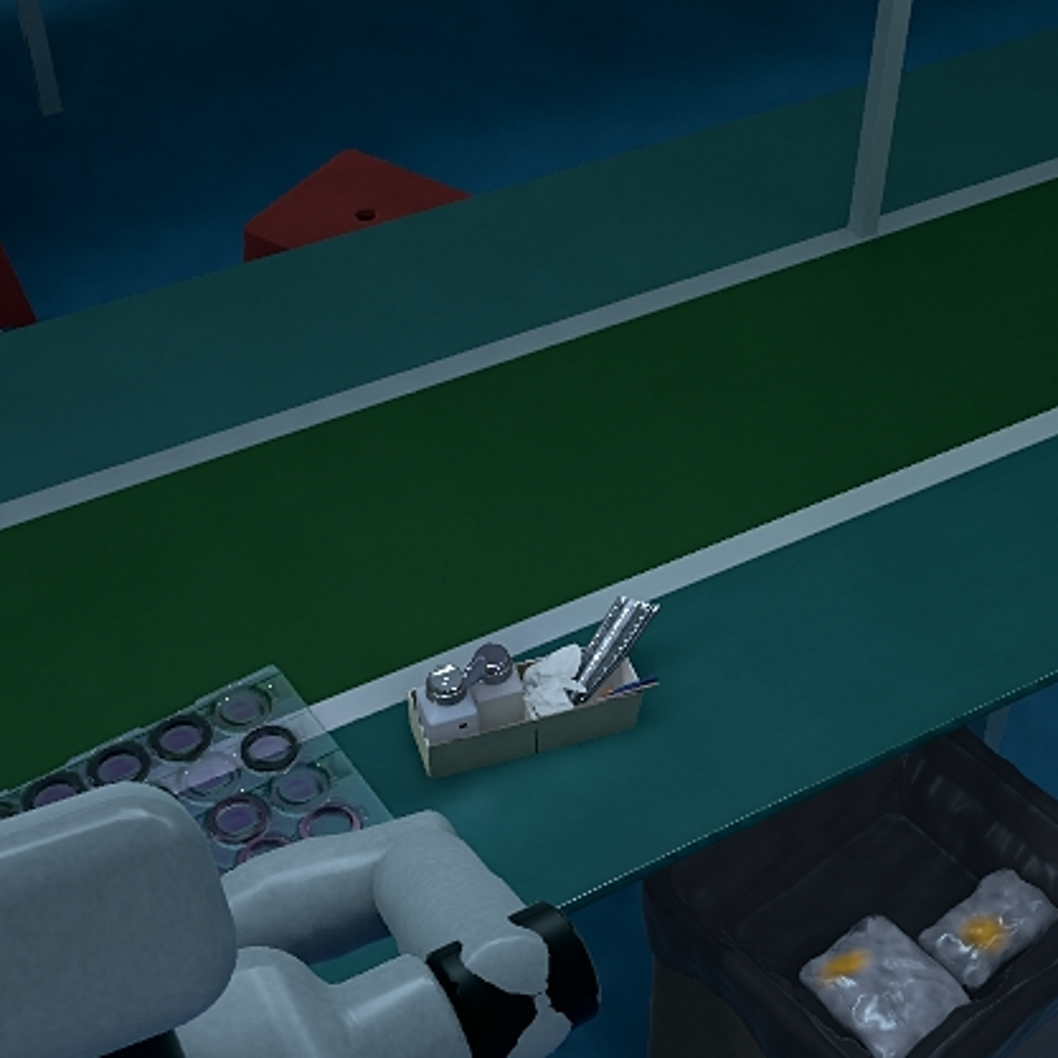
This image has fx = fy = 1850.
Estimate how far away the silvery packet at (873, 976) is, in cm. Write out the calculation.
Real size: about 14.0 cm
Edges: (841, 939), (925, 1035)
Size in pixels = sqrt((925 - 841)^2 + (1035 - 939)^2) = 128 px
Depth = focal length * real size / size in pixels = 1850 * 14.0 / 128 = 202.3 cm
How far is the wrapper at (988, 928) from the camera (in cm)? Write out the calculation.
Real size: about 8.2 cm
Edges: (964, 900), (1012, 956)
Size in pixels = sqrt((1012 - 964)^2 + (956 - 900)^2) = 74 px
Depth = focal length * real size / size in pixels = 1850 * 8.2 / 74 = 205.0 cm
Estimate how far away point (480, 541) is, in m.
2.080
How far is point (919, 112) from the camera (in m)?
2.775
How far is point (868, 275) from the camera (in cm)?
247.9
